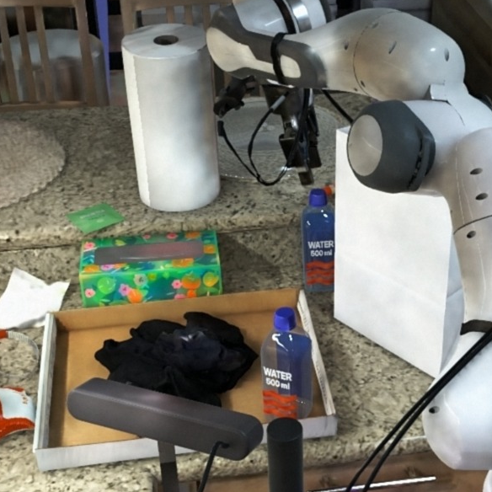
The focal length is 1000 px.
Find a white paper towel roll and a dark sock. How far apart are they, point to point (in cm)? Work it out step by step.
White paper towel roll: pixel (178, 86), depth ≈ 159.6 cm
Dark sock: pixel (204, 346), depth ≈ 148.7 cm
Gap across the image ≈ 40.9 cm
Depth gap = 159.6 - 148.7 = 10.9 cm
Distance = √(gap across the image² + depth gap²) = √(40.9² + 10.9²) = 42.3 cm
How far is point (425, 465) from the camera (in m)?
1.50
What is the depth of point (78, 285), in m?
1.73
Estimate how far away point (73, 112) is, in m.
2.05
